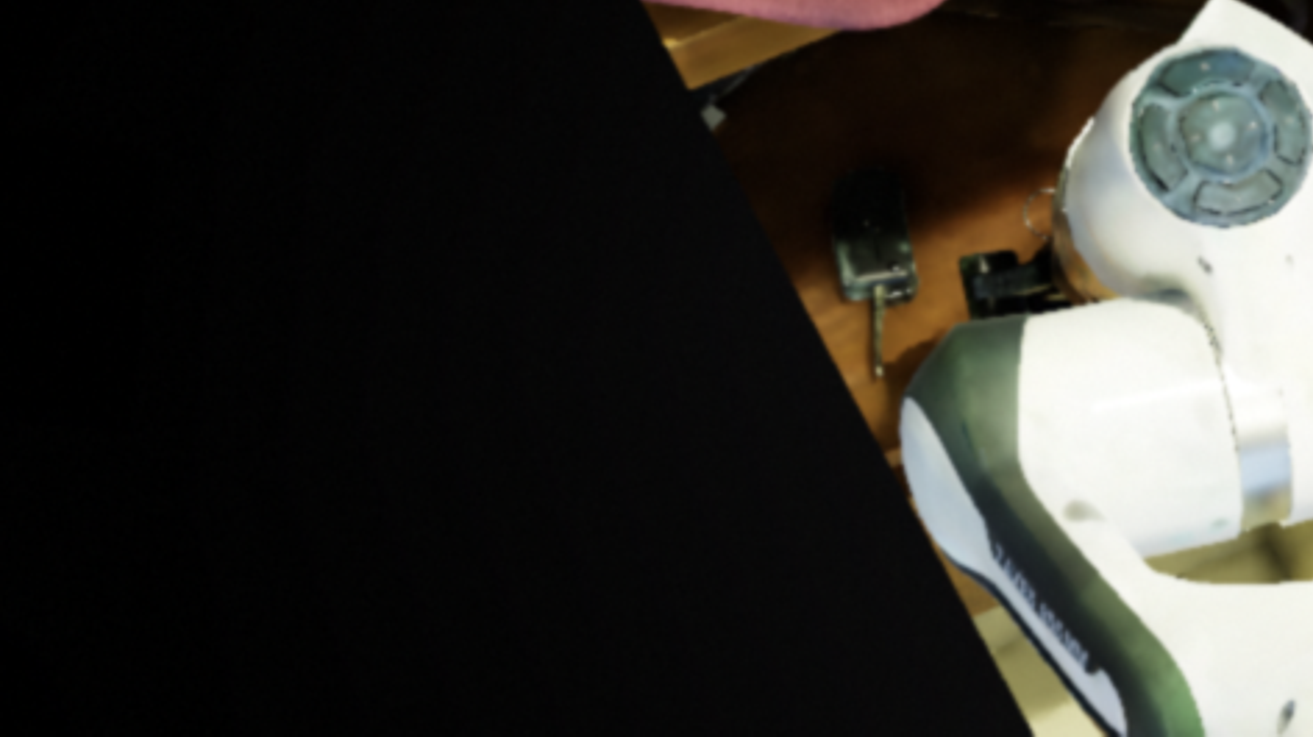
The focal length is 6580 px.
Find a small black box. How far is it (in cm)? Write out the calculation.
Location: (866, 215)
Opposite edges: (840, 278), (914, 264)
Size in the image = sqrt((914 - 840)^2 + (278 - 264)^2) = 75 px
Physical size ≈ 3.2 cm
Distance from the camera = focal length * physical size / size in the image = 6580 * 3.2 / 75 = 280.7 cm
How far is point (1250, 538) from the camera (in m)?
3.05
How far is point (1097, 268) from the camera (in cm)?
248.3
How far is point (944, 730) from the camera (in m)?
0.95
